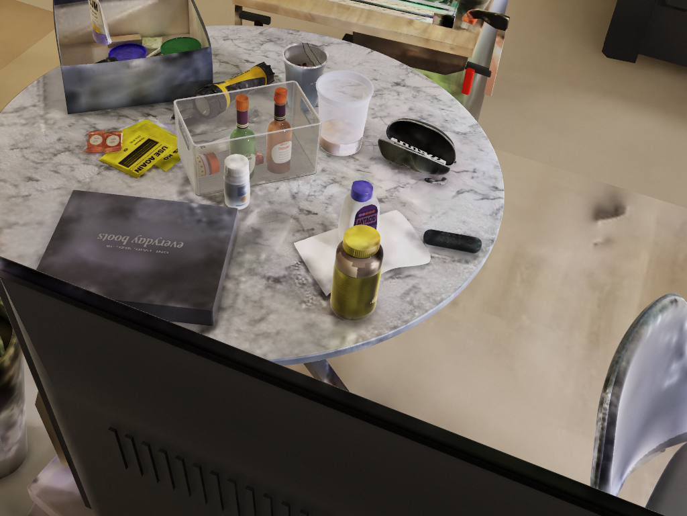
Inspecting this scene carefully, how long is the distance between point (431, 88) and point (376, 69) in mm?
139

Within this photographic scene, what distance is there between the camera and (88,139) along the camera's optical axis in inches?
72.26

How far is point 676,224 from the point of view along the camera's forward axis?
292.0 centimetres

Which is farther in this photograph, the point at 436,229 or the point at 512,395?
the point at 512,395

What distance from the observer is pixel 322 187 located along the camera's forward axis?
1.78 m

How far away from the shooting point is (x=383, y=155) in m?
1.83

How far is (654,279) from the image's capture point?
2.73 m

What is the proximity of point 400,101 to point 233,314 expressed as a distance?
0.74 meters

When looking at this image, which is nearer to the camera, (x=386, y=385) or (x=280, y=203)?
(x=280, y=203)

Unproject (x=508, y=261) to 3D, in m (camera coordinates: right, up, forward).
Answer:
(0.497, -0.011, 2.732)

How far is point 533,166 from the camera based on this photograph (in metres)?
3.08

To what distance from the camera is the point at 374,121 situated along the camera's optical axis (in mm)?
1956

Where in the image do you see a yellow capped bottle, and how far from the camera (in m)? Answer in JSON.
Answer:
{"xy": [345, 291], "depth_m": 1.484}

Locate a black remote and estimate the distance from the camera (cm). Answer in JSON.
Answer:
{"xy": [439, 238], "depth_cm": 167.9}

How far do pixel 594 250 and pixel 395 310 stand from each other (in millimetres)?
1420

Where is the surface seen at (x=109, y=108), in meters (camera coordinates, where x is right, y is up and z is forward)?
(-0.493, 0.315, 1.911)

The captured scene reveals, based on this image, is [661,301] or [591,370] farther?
[591,370]

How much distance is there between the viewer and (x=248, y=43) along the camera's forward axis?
2146 millimetres

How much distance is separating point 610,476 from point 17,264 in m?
0.94

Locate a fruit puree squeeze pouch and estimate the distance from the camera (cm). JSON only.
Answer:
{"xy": [95, 6], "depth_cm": 179.5}
